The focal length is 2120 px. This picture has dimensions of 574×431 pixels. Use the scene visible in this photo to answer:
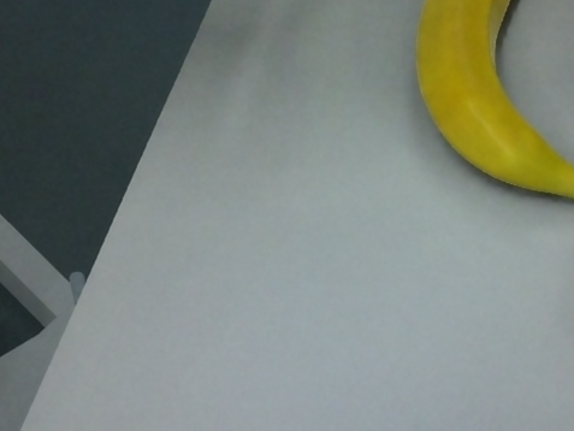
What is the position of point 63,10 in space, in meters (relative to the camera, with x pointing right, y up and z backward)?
(-0.226, 0.207, -2.140)

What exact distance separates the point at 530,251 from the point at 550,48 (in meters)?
0.122

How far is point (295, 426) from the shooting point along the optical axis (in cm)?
92.0

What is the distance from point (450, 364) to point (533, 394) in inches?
1.54

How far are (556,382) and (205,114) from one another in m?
0.221

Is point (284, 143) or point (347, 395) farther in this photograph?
point (284, 143)

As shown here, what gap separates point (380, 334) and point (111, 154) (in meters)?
1.110

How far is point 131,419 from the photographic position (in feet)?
3.036

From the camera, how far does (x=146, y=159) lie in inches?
39.71

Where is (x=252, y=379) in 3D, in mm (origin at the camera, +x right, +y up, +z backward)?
(-15, -72, -935)

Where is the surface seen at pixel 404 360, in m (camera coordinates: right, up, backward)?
(0.052, -0.064, -0.938)

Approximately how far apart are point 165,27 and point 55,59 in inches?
4.50

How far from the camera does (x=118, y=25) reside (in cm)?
212.5

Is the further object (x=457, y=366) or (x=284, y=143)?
(x=284, y=143)

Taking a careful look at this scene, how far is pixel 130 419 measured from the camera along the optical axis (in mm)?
925

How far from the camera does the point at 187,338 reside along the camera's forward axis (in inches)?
37.35

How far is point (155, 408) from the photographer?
92.8 cm

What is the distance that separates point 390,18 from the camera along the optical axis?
105.5 centimetres

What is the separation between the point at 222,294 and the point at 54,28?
3.948 ft

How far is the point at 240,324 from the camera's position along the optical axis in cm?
95.2
